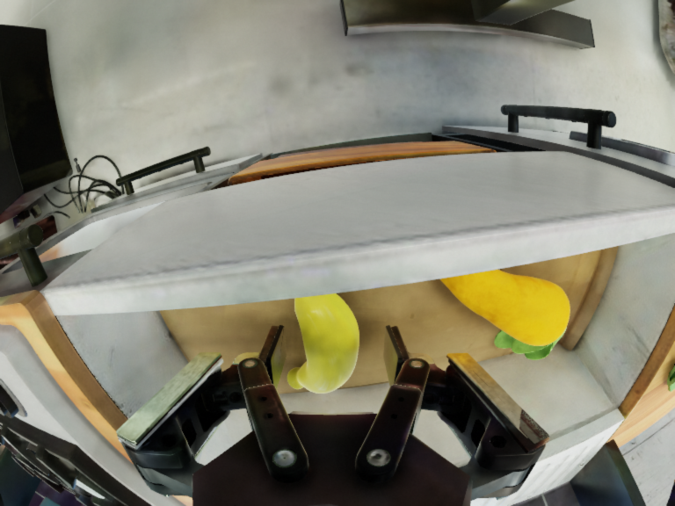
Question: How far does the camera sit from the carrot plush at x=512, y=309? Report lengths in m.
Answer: 0.143 m

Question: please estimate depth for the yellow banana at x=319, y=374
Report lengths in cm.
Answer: 15.7 cm

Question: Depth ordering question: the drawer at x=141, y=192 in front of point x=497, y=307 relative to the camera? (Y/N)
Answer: N

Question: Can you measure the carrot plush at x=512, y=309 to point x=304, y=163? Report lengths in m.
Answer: 0.237 m

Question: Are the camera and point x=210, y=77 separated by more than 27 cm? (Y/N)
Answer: Y

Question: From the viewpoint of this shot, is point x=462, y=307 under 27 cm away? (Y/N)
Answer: Y

